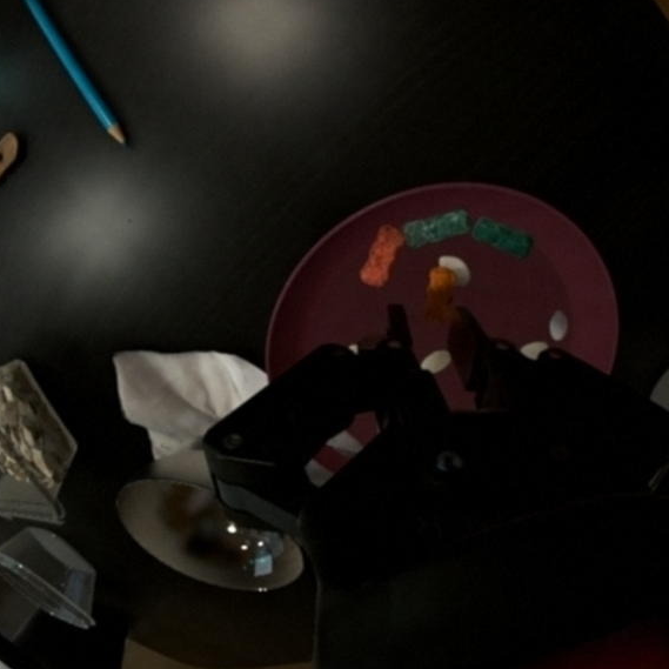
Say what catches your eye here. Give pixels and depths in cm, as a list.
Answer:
- green sweet (501,238): 15.8 cm
- red gummy candy (372,271): 17.1 cm
- orange sweet (443,294): 17.1 cm
- clear plastic bowl (45,563): 31.5 cm
- blue rod (89,95): 14.1 cm

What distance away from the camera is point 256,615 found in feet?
1.266

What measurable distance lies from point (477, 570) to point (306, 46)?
18.7 centimetres

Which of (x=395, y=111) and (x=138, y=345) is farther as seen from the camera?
(x=138, y=345)

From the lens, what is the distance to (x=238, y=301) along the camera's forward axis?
0.195 metres

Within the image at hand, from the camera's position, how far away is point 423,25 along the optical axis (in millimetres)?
126

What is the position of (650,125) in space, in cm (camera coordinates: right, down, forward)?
(16.6, -10.9, 12.9)

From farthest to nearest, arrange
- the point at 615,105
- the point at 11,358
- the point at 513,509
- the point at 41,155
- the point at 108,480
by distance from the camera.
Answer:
the point at 108,480
the point at 11,358
the point at 41,155
the point at 615,105
the point at 513,509

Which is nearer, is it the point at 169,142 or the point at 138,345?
the point at 169,142

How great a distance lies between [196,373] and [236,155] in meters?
0.125

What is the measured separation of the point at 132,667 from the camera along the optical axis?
0.840 metres

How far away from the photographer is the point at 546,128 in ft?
0.463

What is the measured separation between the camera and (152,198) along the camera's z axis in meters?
0.172

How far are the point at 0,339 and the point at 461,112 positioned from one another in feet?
1.163

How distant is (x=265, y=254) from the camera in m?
0.182

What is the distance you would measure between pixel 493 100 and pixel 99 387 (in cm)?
29.3

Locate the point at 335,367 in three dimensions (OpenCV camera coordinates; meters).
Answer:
(0.000, 0.010, 0.111)

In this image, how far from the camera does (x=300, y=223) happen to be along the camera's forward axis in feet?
0.571
